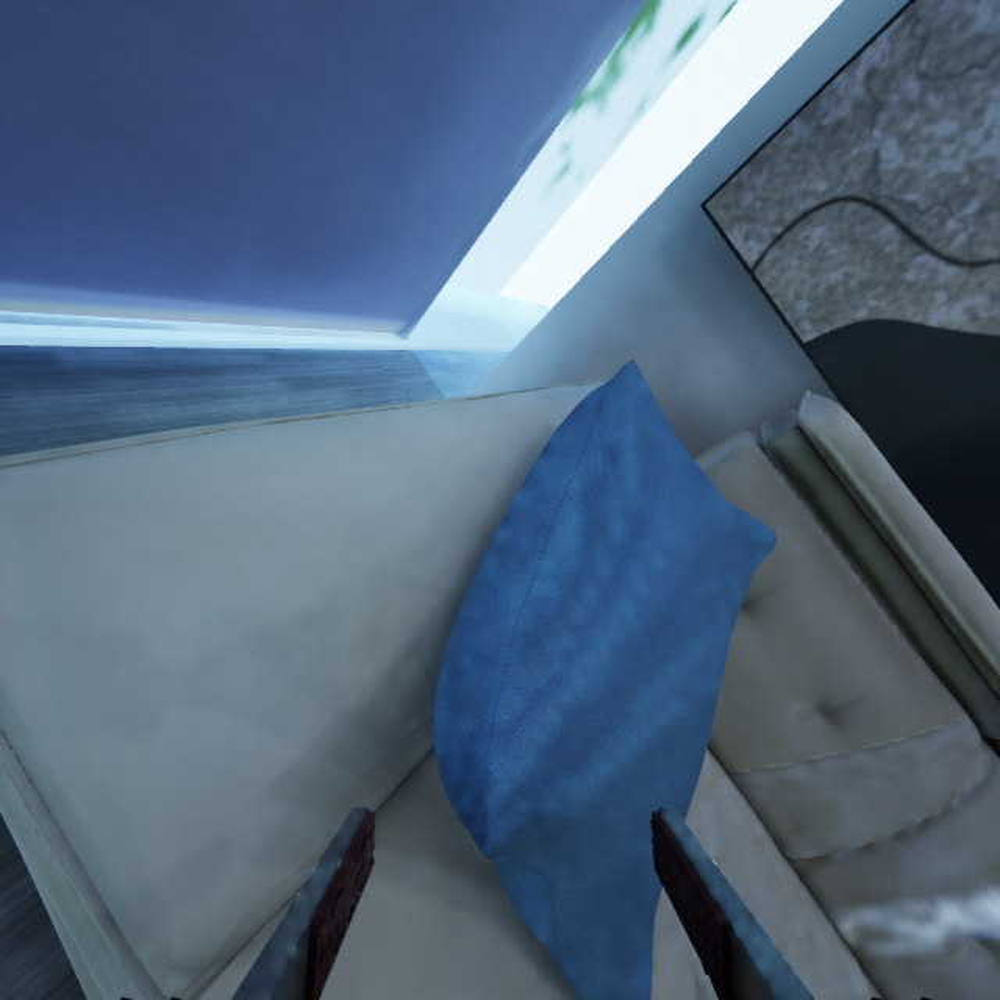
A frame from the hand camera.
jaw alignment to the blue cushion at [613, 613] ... 5 cm to the right, 6 cm up.
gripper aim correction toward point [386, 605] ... 8 cm to the left, 6 cm up.
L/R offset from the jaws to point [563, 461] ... 5 cm to the right.
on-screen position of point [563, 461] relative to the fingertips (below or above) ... Above.
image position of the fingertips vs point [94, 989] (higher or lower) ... Higher.
